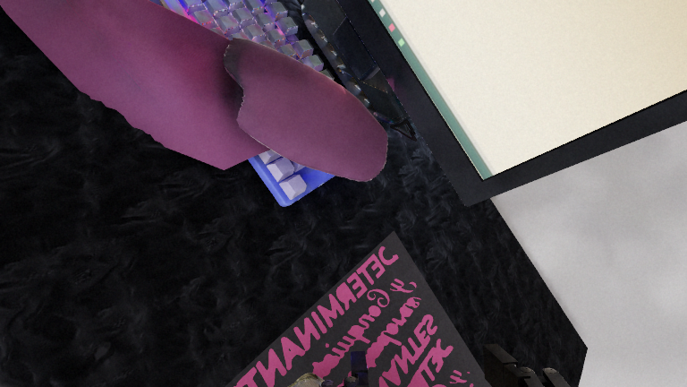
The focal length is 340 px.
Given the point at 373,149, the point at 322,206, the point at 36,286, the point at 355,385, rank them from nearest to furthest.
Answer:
the point at 355,385, the point at 36,286, the point at 373,149, the point at 322,206

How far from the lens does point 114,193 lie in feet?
0.809

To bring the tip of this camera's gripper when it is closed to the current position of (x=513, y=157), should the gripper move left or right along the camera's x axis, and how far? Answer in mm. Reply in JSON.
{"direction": "right", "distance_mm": 110}

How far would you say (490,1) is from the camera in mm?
271

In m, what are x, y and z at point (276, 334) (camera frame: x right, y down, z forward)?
(-0.053, 0.113, 0.276)

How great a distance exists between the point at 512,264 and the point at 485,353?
1.167 ft

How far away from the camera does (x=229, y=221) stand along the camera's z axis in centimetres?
28.6

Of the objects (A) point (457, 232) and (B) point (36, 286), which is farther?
(A) point (457, 232)

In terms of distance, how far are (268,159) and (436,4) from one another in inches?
7.83

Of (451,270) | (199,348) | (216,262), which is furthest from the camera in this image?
(451,270)

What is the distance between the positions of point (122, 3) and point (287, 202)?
0.647 ft

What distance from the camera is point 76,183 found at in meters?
0.237

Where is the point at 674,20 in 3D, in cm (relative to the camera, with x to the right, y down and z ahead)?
(20.2, -10.5, 21.0)

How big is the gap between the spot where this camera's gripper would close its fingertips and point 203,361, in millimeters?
158

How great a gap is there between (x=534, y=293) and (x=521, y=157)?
28.7 centimetres

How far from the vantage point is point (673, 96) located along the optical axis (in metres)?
0.224

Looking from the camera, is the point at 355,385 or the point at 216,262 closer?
the point at 355,385

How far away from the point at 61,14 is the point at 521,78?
13.58 inches

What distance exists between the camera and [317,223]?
1.096ft

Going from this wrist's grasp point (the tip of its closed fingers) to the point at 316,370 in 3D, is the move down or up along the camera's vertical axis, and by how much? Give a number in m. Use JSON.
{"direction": "down", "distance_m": 0.055}

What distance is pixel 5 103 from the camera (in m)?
0.231

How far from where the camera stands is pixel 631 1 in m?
0.219

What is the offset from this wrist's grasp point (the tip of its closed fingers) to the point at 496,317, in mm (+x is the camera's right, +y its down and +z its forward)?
(150, 66, 256)

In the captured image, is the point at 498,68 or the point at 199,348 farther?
the point at 498,68

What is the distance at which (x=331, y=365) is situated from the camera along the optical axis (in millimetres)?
289

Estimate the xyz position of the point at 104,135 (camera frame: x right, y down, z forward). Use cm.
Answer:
(-17.8, -4.3, 25.7)

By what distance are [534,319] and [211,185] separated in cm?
45.4
